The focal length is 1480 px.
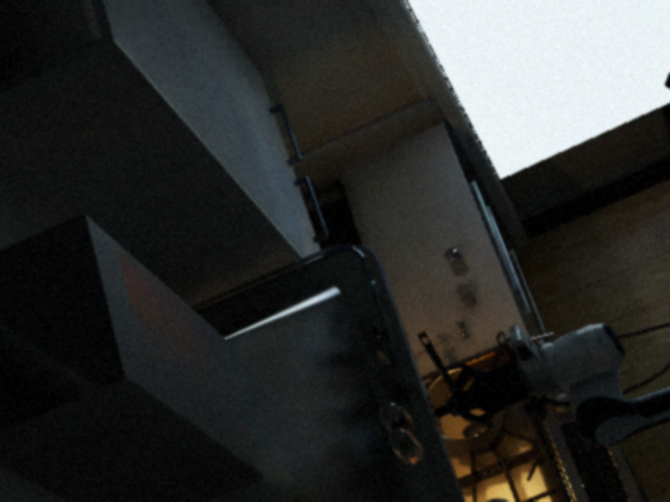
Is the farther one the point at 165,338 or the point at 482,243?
the point at 482,243

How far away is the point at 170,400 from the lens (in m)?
2.113

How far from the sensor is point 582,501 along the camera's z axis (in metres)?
3.334

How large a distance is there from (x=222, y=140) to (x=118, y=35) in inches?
18.19

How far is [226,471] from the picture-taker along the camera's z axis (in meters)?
2.347

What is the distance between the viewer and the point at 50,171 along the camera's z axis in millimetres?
2518

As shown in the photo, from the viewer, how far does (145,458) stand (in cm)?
221.5

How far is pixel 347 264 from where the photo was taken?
2879mm

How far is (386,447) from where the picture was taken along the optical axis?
2.686 m

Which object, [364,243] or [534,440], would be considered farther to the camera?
[364,243]

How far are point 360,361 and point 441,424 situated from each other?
2.520ft

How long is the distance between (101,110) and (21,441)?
614 millimetres

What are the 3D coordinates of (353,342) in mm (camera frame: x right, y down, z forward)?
(36, 173, 2797)

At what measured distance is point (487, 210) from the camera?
3818 mm

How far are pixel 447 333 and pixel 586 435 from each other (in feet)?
3.353

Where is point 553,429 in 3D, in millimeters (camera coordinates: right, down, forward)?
(504, 412, 3421)
